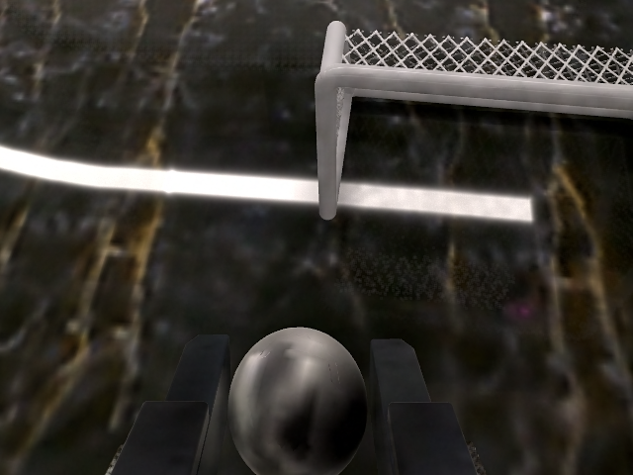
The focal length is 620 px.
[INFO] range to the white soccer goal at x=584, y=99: 0.14 m
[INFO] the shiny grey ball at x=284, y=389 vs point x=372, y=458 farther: point x=372, y=458
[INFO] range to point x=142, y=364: 0.18 m
